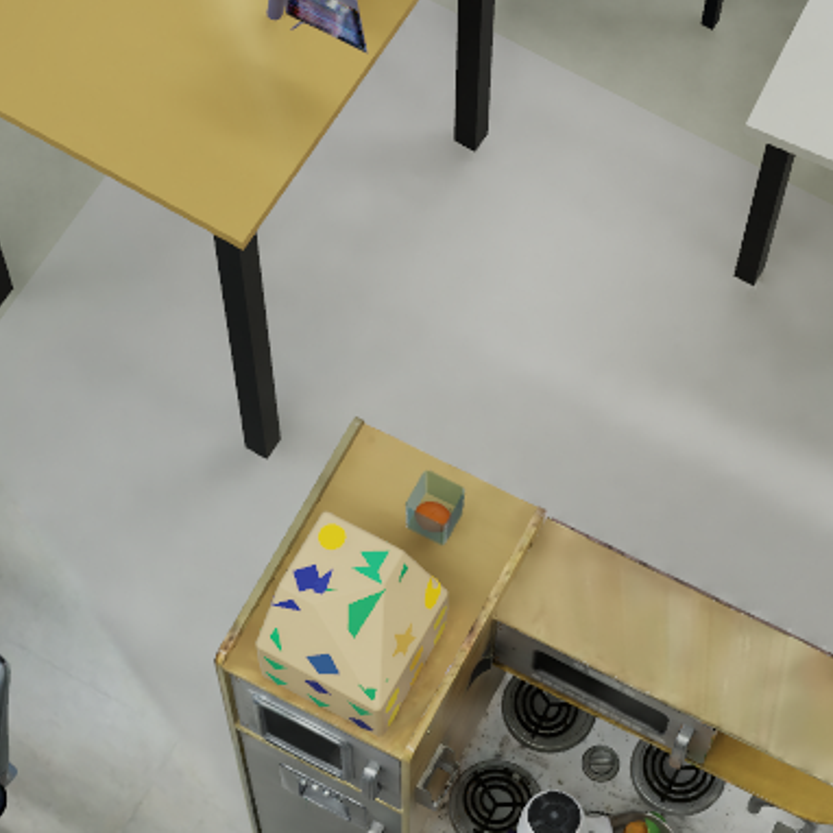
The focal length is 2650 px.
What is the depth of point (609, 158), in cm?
479.5
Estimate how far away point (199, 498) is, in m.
4.56
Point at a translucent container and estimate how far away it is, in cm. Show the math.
Pixel: (432, 485)
Edges: (421, 534), (448, 479)
Size in the image = √((448 - 421)² + (534 - 479)²) = 61 px
True size ≈ 8.3 cm
Distance = focal length × true size / size in the image = 2650 × 8.3 / 61 = 360.6 cm
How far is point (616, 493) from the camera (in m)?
4.54
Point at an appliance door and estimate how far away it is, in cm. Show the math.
Pixel: (286, 718)
Edges: (235, 703), (400, 789)
Size in the image = √((400 - 235)² + (789 - 703)²) = 186 px
True size ≈ 25.0 cm
Distance = focal length × true size / size in the image = 2650 × 25.0 / 186 = 356.2 cm
